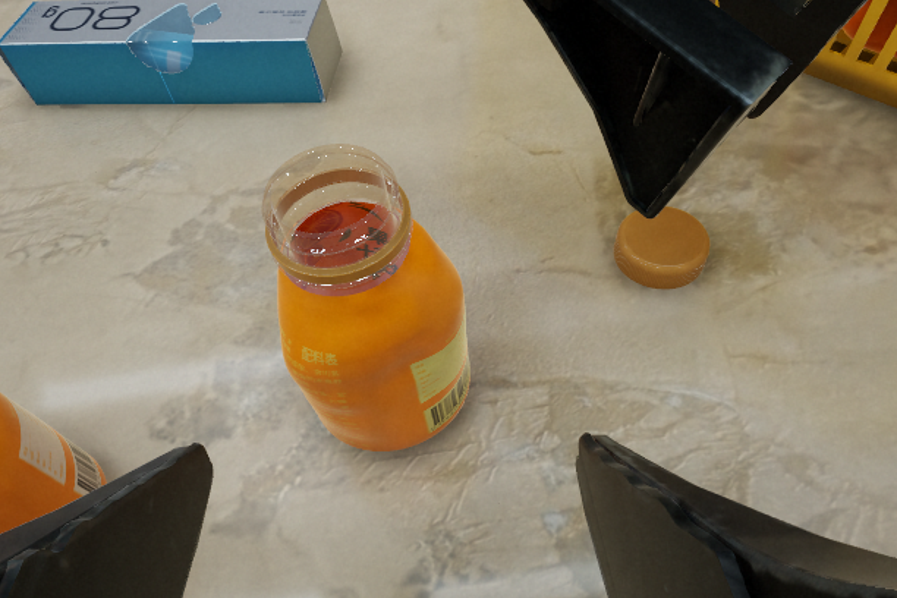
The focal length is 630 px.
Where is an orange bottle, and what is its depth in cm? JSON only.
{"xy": [361, 305], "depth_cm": 17.7}
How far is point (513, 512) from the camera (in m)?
0.23
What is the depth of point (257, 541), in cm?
22.9
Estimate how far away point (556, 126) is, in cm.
34.6
